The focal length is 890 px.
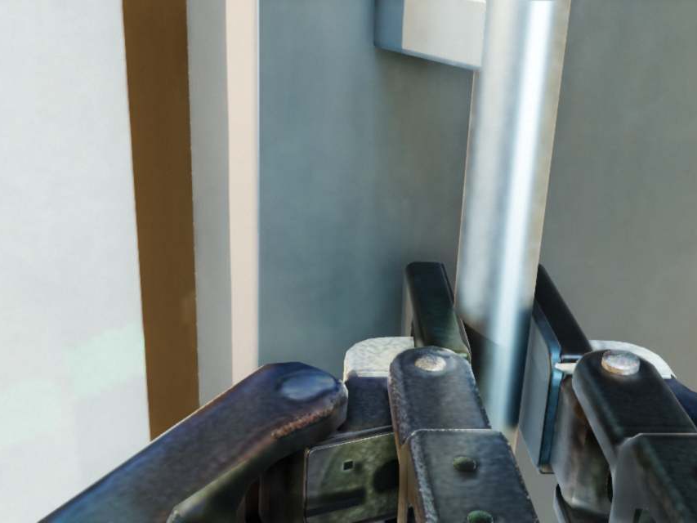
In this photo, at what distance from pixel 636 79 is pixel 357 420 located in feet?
0.372

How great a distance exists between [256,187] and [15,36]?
1.73 inches

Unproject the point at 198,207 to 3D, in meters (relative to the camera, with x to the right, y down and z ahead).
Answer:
(-0.027, -0.010, 0.162)

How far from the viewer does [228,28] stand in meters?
0.140

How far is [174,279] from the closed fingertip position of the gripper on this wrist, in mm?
365

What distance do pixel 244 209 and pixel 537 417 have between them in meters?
0.058

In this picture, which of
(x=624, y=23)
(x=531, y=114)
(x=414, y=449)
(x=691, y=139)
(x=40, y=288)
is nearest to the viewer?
(x=414, y=449)

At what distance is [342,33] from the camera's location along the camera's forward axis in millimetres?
144

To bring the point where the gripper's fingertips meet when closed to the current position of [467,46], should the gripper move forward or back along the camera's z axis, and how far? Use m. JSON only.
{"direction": "back", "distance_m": 0.041}

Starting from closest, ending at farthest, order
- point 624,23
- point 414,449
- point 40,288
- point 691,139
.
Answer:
point 414,449, point 40,288, point 624,23, point 691,139

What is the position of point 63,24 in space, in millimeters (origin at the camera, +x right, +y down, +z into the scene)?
(-45, -38, 141)

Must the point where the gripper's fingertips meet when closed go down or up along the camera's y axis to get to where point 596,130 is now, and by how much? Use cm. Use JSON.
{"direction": "up", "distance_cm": 3.7}

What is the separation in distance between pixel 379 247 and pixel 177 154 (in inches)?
13.04

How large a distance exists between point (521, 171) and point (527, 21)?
2.2 centimetres

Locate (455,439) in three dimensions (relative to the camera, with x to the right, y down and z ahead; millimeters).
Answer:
(12, 20, 103)

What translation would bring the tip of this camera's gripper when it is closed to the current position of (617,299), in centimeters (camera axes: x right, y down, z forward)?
(4.3, 0.0, 4.9)

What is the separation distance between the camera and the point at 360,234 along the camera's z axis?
162 mm

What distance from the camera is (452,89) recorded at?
16.3 cm

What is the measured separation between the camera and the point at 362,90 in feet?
0.495

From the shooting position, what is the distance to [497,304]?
0.141 meters

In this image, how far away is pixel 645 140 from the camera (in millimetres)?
206

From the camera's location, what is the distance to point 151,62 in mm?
479

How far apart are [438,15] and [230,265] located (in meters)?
0.055

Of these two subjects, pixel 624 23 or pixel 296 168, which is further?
pixel 624 23

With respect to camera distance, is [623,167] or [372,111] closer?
[372,111]

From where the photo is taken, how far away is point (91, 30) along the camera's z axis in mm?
144

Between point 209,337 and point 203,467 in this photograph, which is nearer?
point 203,467
